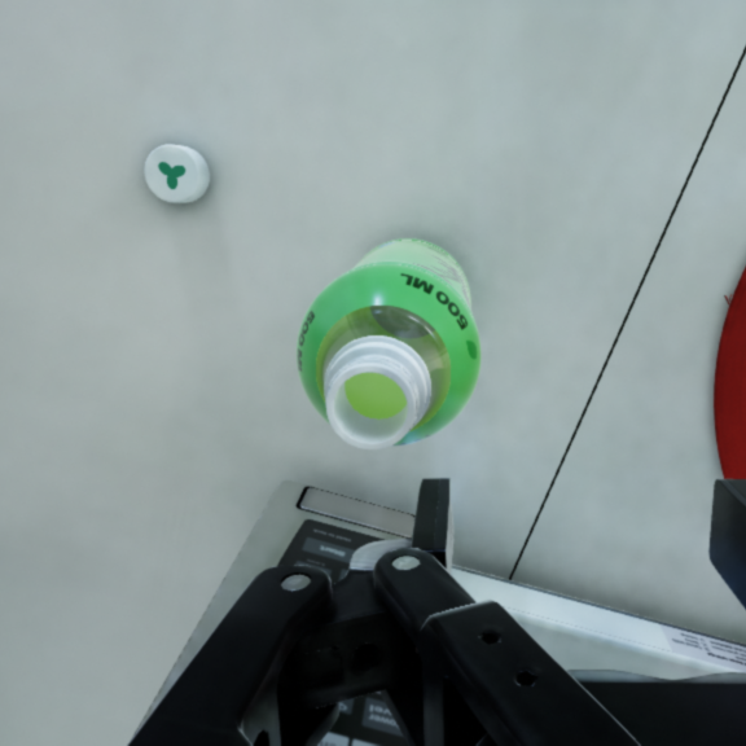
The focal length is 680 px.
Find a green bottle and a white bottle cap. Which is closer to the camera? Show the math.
Green bottle: pixel (382, 321), depth ≈ 21.5 cm
White bottle cap: pixel (188, 184), depth ≈ 35.5 cm
Comparison: 21.5 < 35.5
Closer to the camera: green bottle
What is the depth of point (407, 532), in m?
0.359
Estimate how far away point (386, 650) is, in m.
0.115
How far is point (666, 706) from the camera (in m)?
0.086
